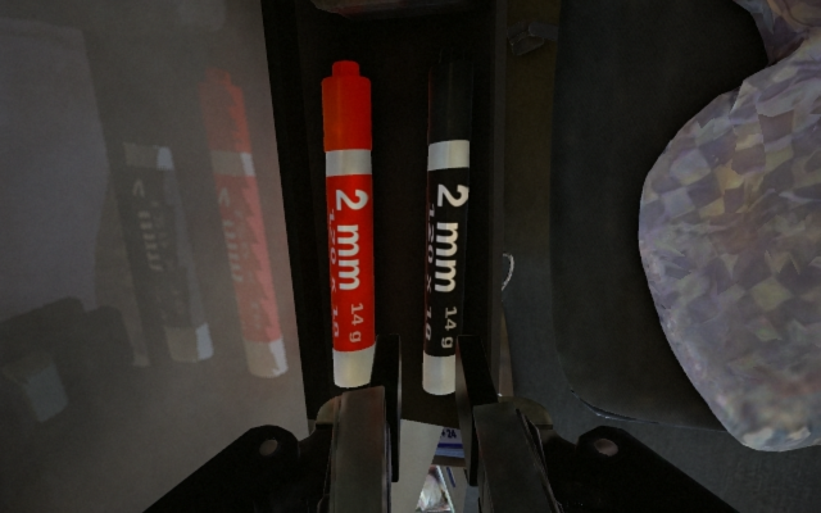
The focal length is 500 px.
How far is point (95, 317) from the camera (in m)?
0.109
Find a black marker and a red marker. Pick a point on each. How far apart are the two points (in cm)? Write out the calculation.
Black marker: pixel (445, 246), depth ≈ 17.0 cm
Red marker: pixel (353, 137), depth ≈ 17.1 cm
Gap across the image ≈ 4.9 cm
Depth gap = 17.1 - 17.0 = 0.1 cm
Distance = √(gap across the image² + depth gap²) = √(4.9² + 0.1²) = 4.9 cm
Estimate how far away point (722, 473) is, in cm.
111.3
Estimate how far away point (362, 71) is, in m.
0.179
